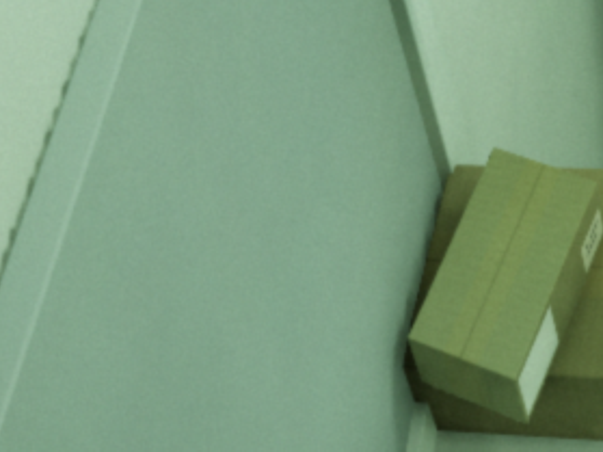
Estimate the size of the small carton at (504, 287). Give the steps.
Physical span ≈ 15.9 cm
Edge pixels: (460, 397), (554, 166)
Span in pixels = √((554 − 460)² + (397 − 166)²) = 249 px
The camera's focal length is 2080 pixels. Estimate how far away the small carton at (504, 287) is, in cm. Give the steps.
Depth = focal length × physical span ÷ span in pixels = 2080 × 15.9 ÷ 249 = 132.8 cm
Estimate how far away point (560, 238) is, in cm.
128.6
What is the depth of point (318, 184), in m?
1.12
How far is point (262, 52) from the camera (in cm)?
103.0
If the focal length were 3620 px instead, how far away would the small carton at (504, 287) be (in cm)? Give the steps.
Depth = focal length × physical span ÷ span in pixels = 3620 × 15.9 ÷ 249 = 231.2 cm
